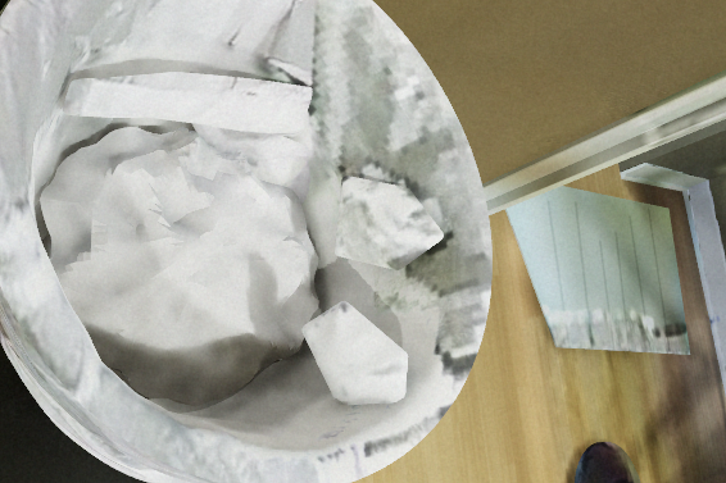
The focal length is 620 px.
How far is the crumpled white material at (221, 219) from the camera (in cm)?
36.1
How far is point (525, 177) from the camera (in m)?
1.18
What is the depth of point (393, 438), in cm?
30.2
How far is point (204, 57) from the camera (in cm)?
36.3
